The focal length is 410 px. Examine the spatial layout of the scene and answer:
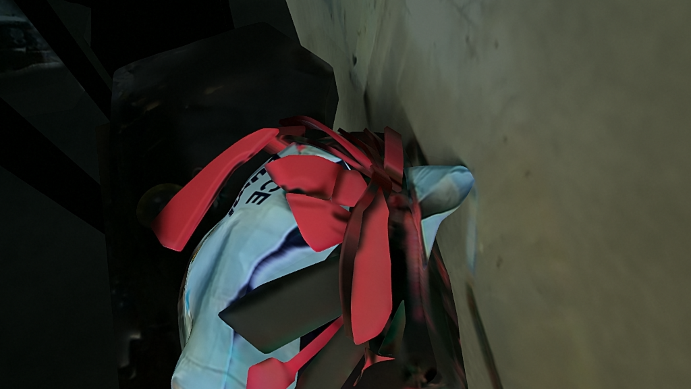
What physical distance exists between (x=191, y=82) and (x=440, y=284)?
1.478ft

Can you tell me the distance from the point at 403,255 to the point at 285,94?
31.2 centimetres

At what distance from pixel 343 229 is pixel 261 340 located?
123 millimetres

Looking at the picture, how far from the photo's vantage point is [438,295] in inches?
19.15

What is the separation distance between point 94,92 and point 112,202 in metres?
0.382

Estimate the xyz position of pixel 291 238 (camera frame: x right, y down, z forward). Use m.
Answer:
(-0.050, 0.041, 0.382)

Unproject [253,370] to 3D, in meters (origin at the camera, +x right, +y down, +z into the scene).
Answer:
(-0.083, 0.158, 0.366)

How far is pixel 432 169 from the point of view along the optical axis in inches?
18.23

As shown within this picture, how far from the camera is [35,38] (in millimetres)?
888

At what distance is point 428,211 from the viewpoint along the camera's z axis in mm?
444

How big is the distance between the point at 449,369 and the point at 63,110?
1.165 meters

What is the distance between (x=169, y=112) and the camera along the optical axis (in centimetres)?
58.8

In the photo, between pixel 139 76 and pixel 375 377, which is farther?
pixel 139 76

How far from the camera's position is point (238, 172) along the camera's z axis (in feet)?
1.789

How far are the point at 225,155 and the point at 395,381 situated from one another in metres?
0.297

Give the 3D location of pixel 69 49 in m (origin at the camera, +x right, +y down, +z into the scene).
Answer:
(-0.489, -0.256, 0.722)

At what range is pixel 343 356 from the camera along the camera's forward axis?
1.238 feet

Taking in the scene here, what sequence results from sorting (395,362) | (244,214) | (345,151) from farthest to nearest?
(345,151), (395,362), (244,214)

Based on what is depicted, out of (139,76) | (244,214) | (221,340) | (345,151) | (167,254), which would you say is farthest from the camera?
(139,76)

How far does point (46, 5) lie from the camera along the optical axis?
64.0cm

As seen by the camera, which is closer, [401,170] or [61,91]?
[401,170]

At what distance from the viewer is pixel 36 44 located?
0.892 m
